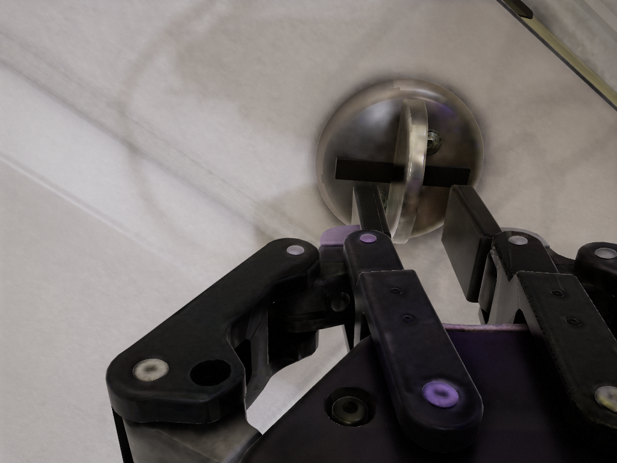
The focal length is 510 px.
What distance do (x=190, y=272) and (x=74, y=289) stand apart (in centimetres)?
5.3

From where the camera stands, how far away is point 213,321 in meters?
0.097

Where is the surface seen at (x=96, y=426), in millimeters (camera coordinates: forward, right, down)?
(264, -110, 101)

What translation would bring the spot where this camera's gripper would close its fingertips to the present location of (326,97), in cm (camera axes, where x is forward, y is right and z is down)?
(1.2, -2.7, -4.3)

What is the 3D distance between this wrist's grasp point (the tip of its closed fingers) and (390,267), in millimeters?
61

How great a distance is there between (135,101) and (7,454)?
0.214 m

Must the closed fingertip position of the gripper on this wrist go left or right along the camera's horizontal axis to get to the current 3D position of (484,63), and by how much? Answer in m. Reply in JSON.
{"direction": "right", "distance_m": 0.028}

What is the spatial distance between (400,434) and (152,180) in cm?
16.3

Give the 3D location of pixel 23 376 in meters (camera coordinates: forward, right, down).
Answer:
(0.249, -0.139, 0.071)

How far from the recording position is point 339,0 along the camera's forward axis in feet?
0.558

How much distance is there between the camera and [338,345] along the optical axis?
25.0 centimetres

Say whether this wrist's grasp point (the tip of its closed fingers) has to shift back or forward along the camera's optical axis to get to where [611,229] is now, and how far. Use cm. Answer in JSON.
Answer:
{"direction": "forward", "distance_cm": 3.4}

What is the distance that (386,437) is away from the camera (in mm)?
76

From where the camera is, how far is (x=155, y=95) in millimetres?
186

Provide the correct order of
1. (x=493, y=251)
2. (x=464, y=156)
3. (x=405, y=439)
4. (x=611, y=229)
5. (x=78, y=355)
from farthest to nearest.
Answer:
1. (x=78, y=355)
2. (x=611, y=229)
3. (x=464, y=156)
4. (x=493, y=251)
5. (x=405, y=439)

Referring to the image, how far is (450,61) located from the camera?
178 mm

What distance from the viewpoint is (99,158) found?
0.205 meters

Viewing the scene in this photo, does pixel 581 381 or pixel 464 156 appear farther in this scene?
pixel 464 156

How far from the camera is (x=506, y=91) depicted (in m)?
0.183

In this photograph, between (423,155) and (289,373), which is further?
(289,373)

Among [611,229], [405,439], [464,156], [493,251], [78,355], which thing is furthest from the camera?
[78,355]

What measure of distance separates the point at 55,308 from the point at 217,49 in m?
0.139

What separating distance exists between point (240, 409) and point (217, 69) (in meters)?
0.131

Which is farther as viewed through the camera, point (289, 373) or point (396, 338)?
point (289, 373)

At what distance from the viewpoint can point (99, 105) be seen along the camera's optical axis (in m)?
0.192

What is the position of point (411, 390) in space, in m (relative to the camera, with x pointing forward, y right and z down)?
(0.075, 0.015, 0.024)

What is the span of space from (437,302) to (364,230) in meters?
0.107
